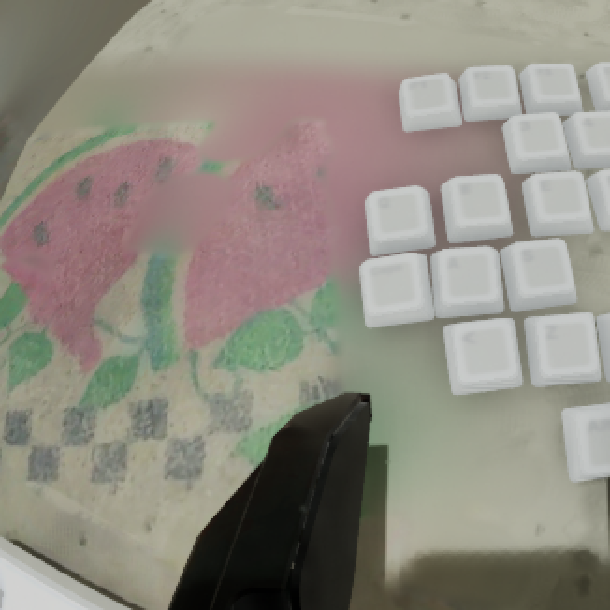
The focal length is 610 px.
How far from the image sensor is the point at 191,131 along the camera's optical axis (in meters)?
0.178

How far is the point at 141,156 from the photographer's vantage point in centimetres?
18.0

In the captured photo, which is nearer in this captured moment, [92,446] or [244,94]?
[92,446]

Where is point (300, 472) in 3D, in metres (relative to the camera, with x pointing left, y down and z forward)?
(0.001, 0.020, 0.071)

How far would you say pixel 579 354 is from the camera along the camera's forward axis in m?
0.119

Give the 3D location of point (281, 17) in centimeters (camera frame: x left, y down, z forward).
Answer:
(1.2, -9.5, 19.0)

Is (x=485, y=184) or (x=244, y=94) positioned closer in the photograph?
(x=485, y=184)

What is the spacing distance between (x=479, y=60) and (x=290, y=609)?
0.157 m

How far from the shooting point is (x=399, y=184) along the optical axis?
0.503 ft

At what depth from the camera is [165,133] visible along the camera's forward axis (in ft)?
0.593

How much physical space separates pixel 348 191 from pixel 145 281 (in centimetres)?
5.8

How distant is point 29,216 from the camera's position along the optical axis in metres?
0.184

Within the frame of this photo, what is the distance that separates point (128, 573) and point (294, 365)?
64 millimetres

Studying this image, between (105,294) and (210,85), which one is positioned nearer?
(105,294)

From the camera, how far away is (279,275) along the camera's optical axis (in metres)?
0.151

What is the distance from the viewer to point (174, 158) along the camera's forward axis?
17.6 centimetres

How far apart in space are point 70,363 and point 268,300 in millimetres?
58
